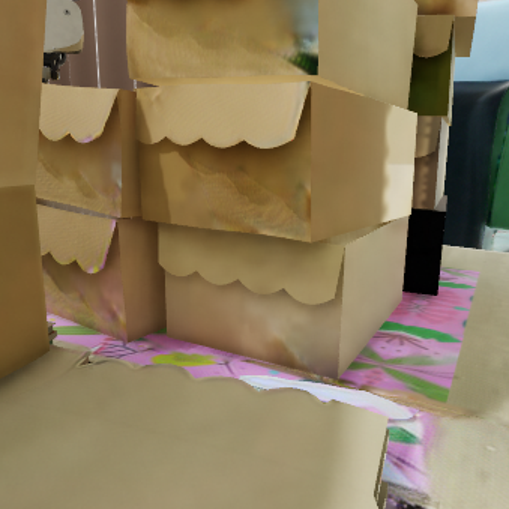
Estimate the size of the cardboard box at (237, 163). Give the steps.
Real span: about 16.8 cm
Edge pixels: (139, 166), (414, 159)
Span in pixels = sqrt((414 - 139)^2 + (166 - 159)^2) = 275 px
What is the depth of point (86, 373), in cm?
17.9
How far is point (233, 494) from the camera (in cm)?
11.9
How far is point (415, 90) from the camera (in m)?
0.342
